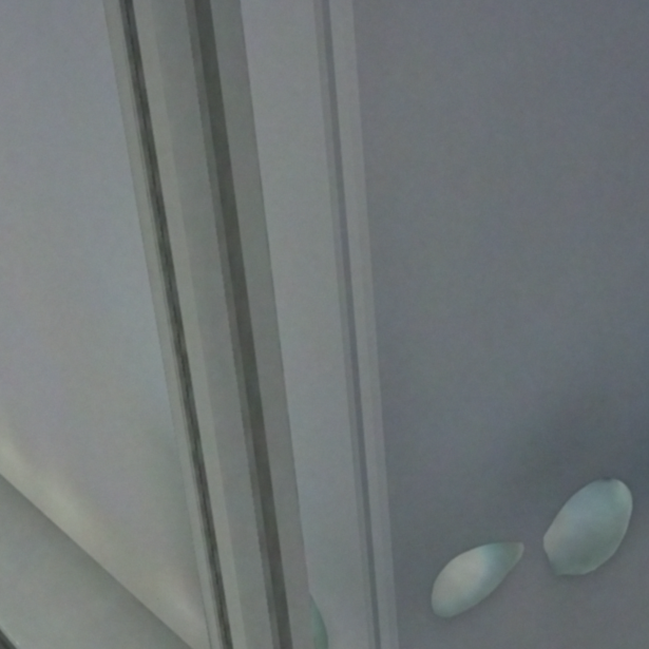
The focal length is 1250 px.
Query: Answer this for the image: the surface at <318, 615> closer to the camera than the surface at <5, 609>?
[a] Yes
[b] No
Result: [a] Yes
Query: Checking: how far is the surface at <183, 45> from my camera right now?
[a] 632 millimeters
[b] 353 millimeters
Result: [b] 353 millimeters
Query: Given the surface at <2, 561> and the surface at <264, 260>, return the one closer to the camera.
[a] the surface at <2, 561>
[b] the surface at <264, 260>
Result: [b] the surface at <264, 260>
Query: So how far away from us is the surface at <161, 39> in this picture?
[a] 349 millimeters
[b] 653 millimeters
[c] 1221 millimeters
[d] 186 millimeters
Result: [a] 349 millimeters
